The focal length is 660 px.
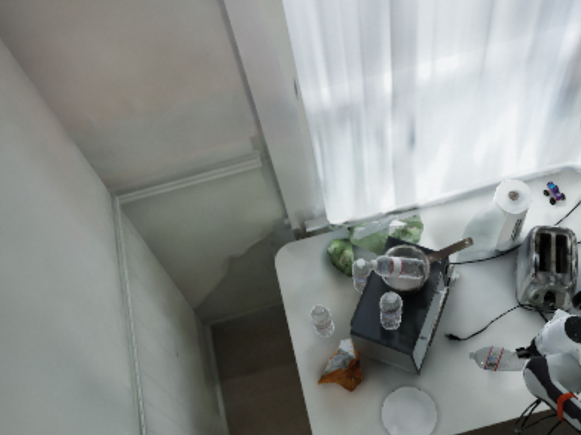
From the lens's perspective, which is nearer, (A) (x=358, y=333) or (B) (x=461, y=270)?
(A) (x=358, y=333)

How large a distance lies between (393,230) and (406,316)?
40.8cm

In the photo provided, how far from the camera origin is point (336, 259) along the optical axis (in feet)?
7.721

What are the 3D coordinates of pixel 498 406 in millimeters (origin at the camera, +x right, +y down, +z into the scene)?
(650, 590, 2060)

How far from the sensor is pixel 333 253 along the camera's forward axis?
2.366 m

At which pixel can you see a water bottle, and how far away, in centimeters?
(498, 357), 208.0 centimeters

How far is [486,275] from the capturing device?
2.272 meters

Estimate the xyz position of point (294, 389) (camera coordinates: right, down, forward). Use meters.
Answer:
(0.021, 0.759, 2.935)

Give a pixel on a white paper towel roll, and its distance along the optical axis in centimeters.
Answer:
(489, 236), 223.4 centimeters

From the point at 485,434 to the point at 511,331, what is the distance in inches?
30.20

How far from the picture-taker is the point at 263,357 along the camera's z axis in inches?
119.25

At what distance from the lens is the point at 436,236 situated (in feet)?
7.780

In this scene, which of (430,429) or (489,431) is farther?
(489,431)

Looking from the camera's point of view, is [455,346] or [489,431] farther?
[489,431]

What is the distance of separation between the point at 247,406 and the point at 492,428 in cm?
104.4

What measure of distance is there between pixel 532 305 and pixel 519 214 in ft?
1.035

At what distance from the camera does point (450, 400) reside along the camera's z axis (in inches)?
82.31

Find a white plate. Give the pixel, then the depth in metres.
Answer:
(415, 423), 2.070 metres

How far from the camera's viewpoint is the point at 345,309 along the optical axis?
2.290 meters

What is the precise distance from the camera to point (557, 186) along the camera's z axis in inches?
94.33
